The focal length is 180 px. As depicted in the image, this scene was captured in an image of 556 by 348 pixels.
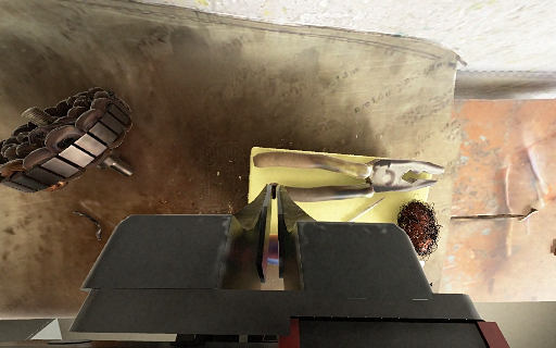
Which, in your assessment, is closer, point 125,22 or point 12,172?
point 12,172

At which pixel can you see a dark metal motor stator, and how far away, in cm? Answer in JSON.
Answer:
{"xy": [83, 123], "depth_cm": 16.8}

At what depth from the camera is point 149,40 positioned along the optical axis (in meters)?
0.218

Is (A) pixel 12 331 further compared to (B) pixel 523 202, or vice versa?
(A) pixel 12 331

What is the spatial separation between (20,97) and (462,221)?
2.215 feet

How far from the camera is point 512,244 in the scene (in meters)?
0.303

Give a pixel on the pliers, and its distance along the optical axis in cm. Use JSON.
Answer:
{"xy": [381, 178], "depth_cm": 18.0}

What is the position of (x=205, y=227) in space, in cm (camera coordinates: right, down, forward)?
(-1.3, 0.9, 3.2)

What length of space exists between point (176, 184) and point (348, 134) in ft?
0.873

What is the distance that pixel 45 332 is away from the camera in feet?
3.347

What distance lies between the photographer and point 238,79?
0.820 ft

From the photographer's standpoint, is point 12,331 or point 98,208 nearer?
point 98,208

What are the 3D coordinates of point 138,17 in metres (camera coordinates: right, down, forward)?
(-0.148, -0.165, 0.192)

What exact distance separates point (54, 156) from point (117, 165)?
0.281ft

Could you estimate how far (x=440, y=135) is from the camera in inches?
10.53

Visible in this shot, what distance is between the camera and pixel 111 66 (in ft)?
0.778

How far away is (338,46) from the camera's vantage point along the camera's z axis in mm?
219

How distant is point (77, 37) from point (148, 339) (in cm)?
166.8

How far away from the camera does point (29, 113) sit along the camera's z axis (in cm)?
17.4
